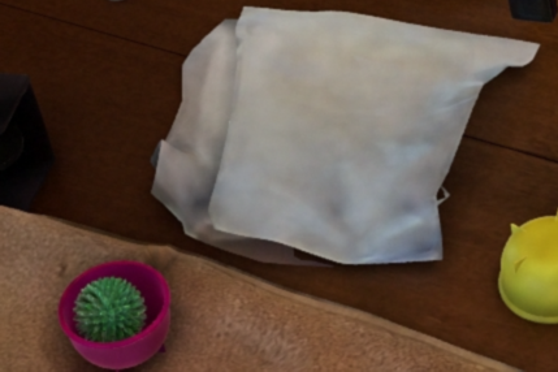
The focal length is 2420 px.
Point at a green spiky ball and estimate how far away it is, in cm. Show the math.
Position in the image: (122, 316)
Edge pixels: (74, 316), (141, 303)
Size in pixels = √((141 − 74)² + (316 − 303)²) = 68 px
Real size ≈ 3.7 cm
Distance = focal length × real size / size in pixels = 2420 × 3.7 / 68 = 131.7 cm
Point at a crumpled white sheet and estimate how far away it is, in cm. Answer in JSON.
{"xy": [299, 93], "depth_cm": 141.7}
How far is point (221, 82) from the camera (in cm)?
145.3
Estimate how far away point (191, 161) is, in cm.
138.5
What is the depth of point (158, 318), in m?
1.280
